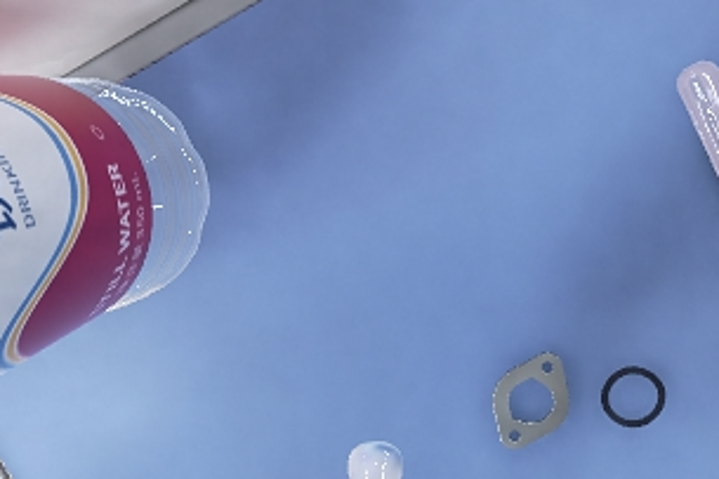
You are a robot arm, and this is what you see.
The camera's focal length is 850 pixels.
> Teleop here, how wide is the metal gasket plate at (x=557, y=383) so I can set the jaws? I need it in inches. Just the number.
0.9
